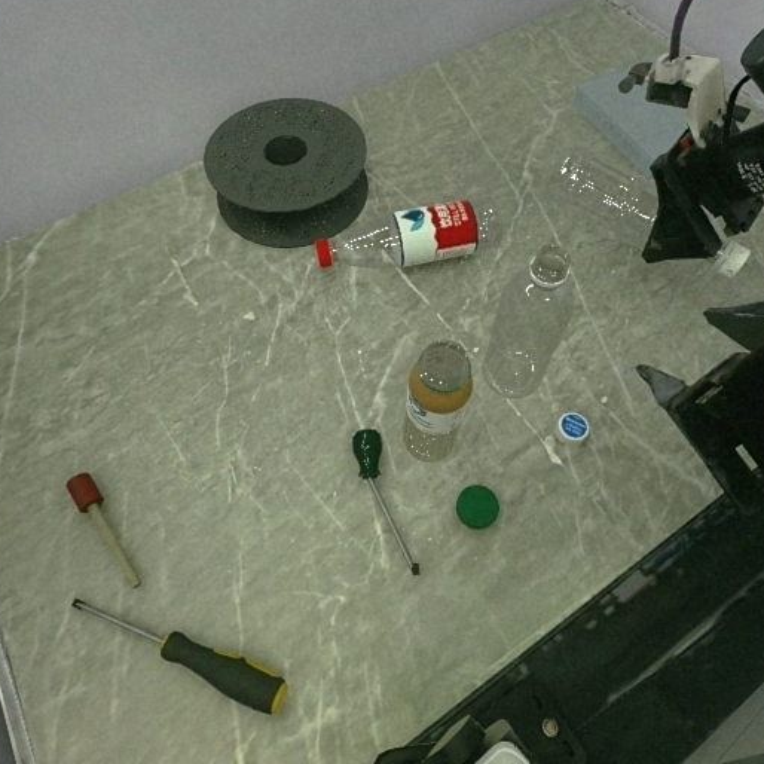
The real width of the dark grey round spool is roughly 20.8 centimeters.
Comparing the dark grey round spool with the long screwdriver at pixel 363,454, the nearer to the camera is the long screwdriver.
The Euclidean distance from the dark grey round spool at pixel 292,156 to the toy mallet at pixel 82,485 measures 45.9 centimeters.
The segment joining the clear bottle at pixel 522,348 and the bottle at pixel 431,437 has a length of 11.3 centimeters.
Edge to edge, the clear bottle at pixel 522,348 spans 6.3 centimeters.
